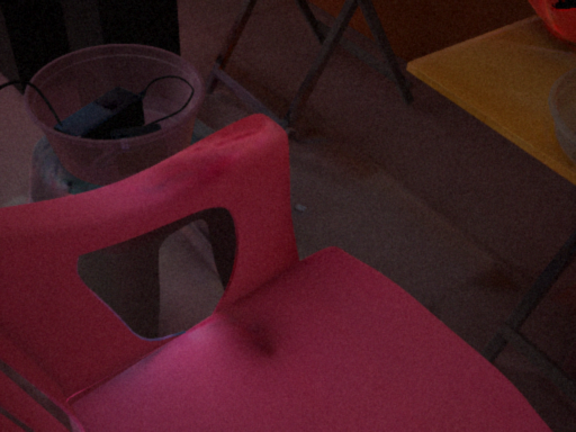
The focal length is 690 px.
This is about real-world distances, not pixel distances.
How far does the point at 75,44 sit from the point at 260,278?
625 mm

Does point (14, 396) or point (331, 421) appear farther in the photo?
point (331, 421)

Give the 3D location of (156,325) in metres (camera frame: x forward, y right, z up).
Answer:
(1.044, -0.199, -0.167)

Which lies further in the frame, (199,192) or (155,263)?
(155,263)

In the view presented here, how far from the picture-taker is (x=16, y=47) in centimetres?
149.2

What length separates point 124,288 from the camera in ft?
3.180

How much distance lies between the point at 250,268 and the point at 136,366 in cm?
16.5

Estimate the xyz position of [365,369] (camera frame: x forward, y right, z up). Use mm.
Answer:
(738, 83, -165)

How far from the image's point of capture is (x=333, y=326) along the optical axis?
77.3 centimetres

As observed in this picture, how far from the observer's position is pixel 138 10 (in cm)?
109.4

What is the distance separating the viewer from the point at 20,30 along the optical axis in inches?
58.15

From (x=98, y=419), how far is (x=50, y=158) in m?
0.435

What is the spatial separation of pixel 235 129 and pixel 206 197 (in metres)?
0.079

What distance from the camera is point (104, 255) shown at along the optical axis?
93.8 centimetres

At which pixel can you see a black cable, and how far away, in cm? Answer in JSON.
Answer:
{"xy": [142, 92], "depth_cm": 102.4}

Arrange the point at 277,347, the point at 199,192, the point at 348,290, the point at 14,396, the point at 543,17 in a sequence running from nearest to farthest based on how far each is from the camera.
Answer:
the point at 14,396 < the point at 199,192 < the point at 277,347 < the point at 348,290 < the point at 543,17

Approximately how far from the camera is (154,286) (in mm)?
1001

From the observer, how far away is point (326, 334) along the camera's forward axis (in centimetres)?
76.6
